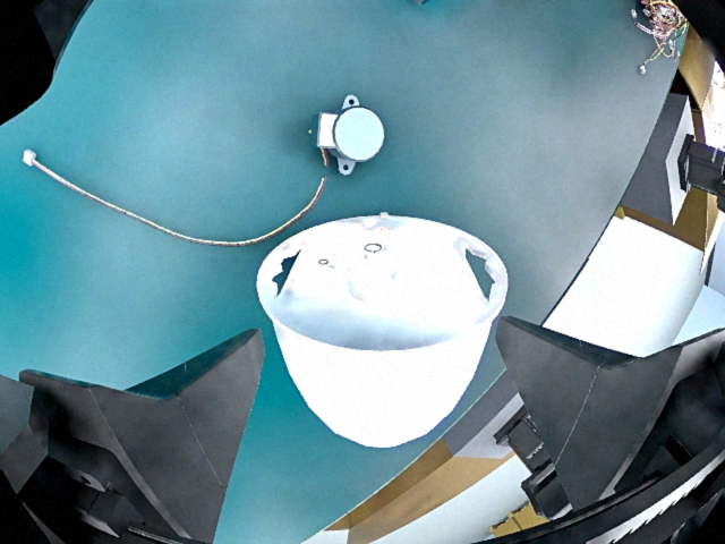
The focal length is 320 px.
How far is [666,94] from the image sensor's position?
7.92 inches

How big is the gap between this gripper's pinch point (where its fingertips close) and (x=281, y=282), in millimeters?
68

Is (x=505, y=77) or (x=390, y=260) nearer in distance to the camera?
(x=390, y=260)

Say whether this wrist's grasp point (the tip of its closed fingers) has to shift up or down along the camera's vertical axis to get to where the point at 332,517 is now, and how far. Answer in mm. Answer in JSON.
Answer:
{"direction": "down", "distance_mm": 264}

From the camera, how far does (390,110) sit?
0.137m

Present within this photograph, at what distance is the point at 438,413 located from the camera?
105 mm

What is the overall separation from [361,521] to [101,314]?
3.225ft

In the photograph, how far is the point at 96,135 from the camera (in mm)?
96

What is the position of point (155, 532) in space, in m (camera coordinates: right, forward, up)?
(-0.036, 0.033, -0.045)

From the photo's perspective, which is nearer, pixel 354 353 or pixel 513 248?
pixel 354 353

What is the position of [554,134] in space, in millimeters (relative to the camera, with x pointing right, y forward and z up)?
(128, 172, 92)

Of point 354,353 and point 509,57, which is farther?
point 509,57

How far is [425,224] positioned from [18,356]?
26.2 centimetres

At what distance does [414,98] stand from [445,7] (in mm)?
57

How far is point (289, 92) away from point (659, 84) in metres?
0.381

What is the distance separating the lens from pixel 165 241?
12.8cm

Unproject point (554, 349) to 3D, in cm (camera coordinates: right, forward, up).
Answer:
(5.3, 7.6, -2.2)

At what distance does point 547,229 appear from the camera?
205mm

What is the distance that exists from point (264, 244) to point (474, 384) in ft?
0.690

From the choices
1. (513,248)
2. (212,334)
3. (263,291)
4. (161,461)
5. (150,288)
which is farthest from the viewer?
(513,248)

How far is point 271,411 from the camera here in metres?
0.191

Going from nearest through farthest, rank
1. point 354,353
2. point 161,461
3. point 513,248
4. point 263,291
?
point 161,461, point 354,353, point 263,291, point 513,248

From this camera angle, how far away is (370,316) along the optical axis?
0.089m

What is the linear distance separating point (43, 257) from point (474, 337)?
0.649 feet

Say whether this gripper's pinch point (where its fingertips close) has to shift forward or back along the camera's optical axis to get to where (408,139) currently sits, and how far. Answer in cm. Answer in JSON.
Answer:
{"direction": "forward", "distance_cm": 3.5}

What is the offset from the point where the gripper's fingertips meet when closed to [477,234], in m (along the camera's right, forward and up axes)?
(0.063, 0.073, 0.047)

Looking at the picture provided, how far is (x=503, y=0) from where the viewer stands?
0.123 meters
